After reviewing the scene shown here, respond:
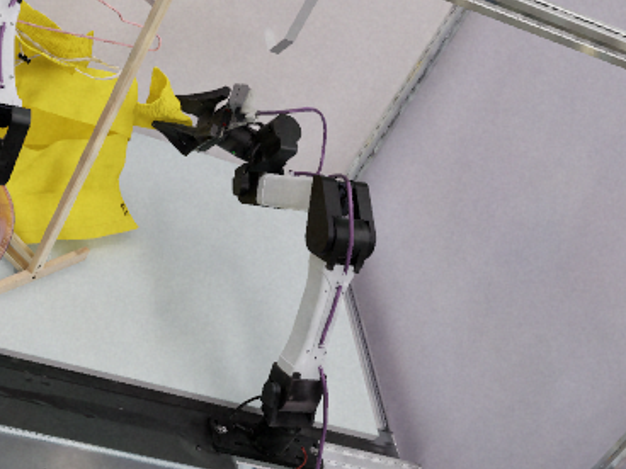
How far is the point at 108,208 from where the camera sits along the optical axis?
225.0 centimetres

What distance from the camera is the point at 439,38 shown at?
8.411 ft

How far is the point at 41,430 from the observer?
1905 mm

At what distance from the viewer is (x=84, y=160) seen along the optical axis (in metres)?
1.98

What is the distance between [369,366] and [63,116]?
2.477 ft

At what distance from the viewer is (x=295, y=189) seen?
207.5cm

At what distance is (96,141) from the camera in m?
1.96

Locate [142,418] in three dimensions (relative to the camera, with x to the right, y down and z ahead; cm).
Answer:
(-27.0, 29.1, 202.4)

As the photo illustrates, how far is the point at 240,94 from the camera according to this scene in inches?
82.65

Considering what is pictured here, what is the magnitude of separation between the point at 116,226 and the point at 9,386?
0.43m

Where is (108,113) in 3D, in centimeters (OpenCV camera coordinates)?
(-31.0, -18.4, 193.1)

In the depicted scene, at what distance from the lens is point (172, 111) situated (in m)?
2.15
